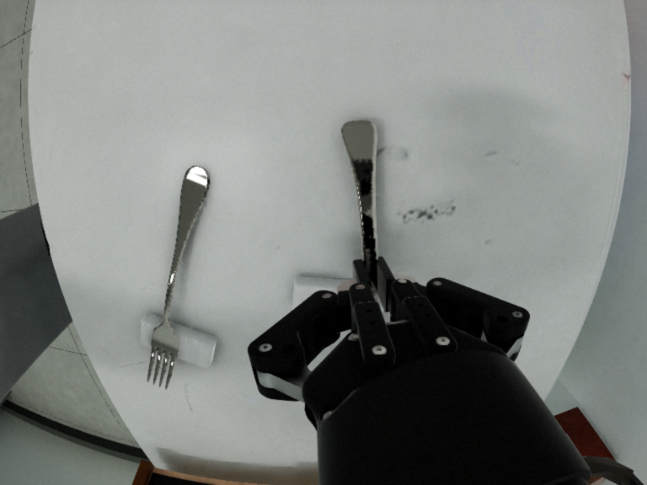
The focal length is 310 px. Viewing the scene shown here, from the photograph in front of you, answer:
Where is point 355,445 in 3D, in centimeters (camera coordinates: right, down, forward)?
(0.8, 4.8, 6.3)

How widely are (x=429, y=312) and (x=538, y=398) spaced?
0.068 m

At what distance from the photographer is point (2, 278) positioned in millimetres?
247

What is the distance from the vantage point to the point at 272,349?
119 mm

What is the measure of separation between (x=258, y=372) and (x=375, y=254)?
10.6 cm

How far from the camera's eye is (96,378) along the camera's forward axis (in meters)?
0.962

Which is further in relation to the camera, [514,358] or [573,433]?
[573,433]

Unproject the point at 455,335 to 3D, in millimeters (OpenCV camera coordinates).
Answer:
(56, 40, 121)

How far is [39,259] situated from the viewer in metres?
0.321

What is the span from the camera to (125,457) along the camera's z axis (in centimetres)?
107.1

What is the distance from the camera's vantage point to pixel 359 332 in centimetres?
12.2

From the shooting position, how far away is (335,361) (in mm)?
114

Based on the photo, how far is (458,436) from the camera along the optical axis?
0.167ft

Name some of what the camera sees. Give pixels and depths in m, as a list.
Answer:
- silver knife [366,131]: 0.177 m
- silver fork [198,182]: 0.207 m

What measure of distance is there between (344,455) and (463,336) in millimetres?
79

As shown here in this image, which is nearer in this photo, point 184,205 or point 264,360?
point 264,360

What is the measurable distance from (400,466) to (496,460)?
1.9cm

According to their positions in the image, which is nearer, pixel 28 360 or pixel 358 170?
pixel 358 170
